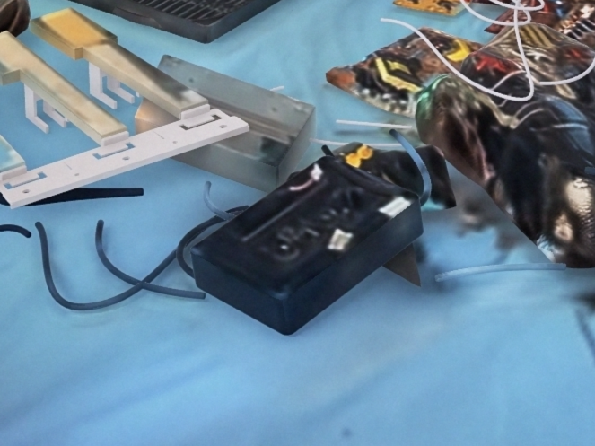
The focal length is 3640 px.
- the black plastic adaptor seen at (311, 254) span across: 0.12 metres.
